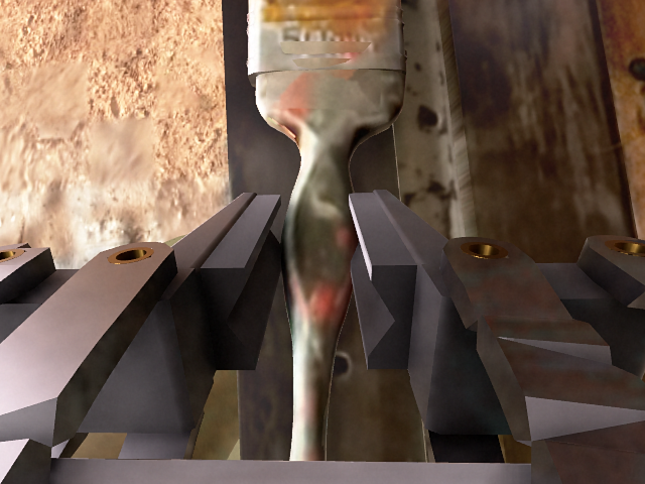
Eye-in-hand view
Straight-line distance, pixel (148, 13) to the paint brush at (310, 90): 1434 mm.
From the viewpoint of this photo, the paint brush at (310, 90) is 106 mm away.
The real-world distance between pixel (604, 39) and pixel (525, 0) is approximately 35 mm.
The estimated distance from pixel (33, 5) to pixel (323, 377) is 1738 mm.
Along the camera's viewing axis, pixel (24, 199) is 1100 mm out.
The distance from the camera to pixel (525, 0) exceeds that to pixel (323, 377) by 42 mm.
